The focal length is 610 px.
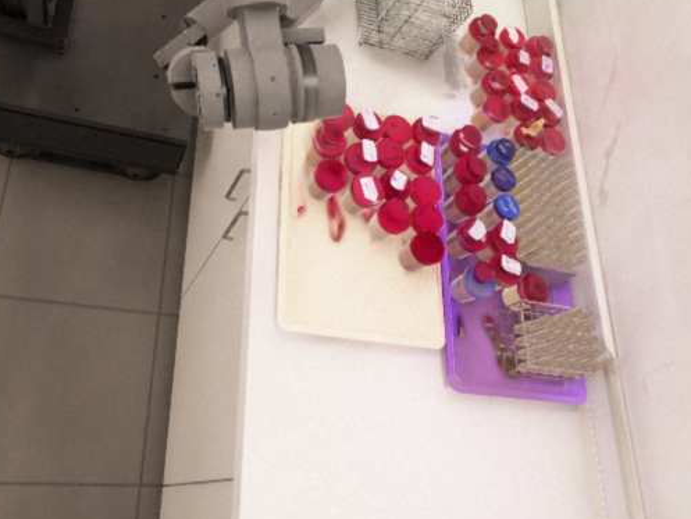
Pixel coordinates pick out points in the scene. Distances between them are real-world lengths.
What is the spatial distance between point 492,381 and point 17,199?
136.3 cm

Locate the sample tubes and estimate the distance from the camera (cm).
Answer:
[548,216], 102.9 cm

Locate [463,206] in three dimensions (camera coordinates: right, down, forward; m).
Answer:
(0.194, -0.087, 1.009)

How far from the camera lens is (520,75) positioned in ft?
3.893

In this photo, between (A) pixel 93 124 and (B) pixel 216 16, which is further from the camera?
(A) pixel 93 124

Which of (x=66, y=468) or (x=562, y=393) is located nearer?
(x=562, y=393)

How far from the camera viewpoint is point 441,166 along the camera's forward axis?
1.095 m

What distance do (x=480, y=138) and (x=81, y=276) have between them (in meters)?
1.155

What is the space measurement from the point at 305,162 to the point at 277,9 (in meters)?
0.403

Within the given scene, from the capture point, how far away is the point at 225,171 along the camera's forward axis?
131.8 cm

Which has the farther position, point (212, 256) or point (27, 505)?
point (27, 505)

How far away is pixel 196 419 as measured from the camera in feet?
3.998

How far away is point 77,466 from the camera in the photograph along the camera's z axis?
1492 mm

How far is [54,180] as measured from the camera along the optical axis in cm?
170.2

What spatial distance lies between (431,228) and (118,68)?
92.7 cm

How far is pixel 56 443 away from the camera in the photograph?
1.490 meters

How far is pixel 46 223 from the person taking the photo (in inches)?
65.08

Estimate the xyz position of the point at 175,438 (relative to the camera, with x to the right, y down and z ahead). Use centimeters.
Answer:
(-39.3, 41.5, 140.3)
